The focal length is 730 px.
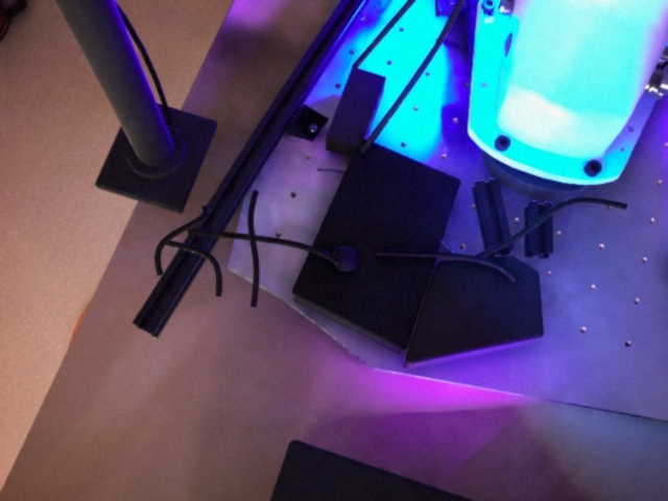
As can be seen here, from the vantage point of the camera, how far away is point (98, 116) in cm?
153.0

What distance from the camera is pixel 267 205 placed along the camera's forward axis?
2.187 feet

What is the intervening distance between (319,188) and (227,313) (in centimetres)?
14.1

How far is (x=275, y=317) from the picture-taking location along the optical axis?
646 mm

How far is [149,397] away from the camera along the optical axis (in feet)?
2.040

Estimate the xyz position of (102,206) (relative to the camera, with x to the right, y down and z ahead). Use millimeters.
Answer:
(-464, -89, 1471)

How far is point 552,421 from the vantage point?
2.044 ft

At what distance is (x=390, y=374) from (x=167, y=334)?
0.197 m

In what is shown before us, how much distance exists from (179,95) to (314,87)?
0.909 m

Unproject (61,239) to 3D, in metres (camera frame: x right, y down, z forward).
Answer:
(-0.539, -0.022, 1.448)

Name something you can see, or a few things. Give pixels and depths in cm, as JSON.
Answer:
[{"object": "black box", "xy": [412, 212], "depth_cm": 63.3}]

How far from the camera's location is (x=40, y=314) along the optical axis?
4.601 ft

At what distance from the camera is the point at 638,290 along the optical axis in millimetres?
652

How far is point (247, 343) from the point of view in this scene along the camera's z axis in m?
0.638

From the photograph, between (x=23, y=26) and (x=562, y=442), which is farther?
(x=23, y=26)

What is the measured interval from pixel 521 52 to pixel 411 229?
16.9cm

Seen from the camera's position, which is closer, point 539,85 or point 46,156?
point 539,85

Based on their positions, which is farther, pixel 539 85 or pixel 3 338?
pixel 3 338
